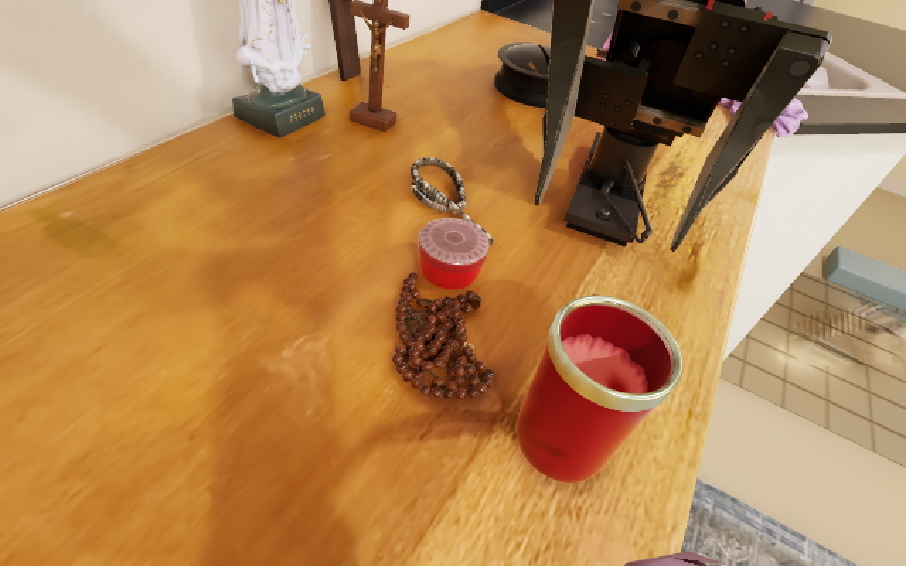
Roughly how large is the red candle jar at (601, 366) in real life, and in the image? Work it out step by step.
Physical size ≈ 12.6 cm
Edge pixels: (522, 453), (651, 312)
Apparent size = √((651 - 522)² + (453 - 312)²) = 191 px
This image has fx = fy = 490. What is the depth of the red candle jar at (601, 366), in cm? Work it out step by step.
Distance from the camera = focal length · physical size / apparent size = 490 · 12.6 / 191 = 32.3 cm
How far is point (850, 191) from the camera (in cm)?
111.4
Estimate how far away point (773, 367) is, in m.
1.669
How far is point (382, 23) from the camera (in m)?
0.561
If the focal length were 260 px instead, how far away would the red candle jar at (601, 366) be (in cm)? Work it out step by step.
Distance from the camera = focal length · physical size / apparent size = 260 · 12.6 / 191 = 17.2 cm
